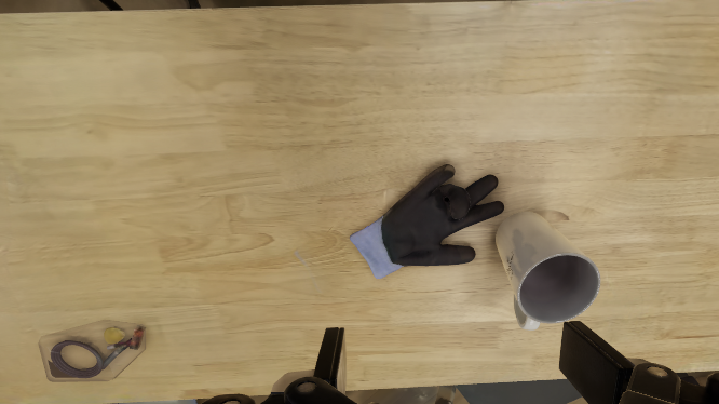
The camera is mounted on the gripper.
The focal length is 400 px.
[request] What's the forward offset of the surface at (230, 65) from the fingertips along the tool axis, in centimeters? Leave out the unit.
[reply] 30.4
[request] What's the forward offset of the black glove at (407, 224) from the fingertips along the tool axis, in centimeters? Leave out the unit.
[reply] 32.4
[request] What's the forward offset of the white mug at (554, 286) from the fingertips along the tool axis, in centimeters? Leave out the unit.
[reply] 26.8
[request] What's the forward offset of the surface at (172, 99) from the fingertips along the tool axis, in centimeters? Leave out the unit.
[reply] 31.5
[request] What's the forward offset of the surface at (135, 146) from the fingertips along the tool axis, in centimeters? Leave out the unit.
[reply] 32.8
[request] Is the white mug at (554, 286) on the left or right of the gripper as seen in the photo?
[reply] right
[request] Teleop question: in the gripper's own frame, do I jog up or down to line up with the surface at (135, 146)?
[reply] up
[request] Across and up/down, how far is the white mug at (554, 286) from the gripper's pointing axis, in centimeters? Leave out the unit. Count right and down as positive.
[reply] (17.4, 7.9)
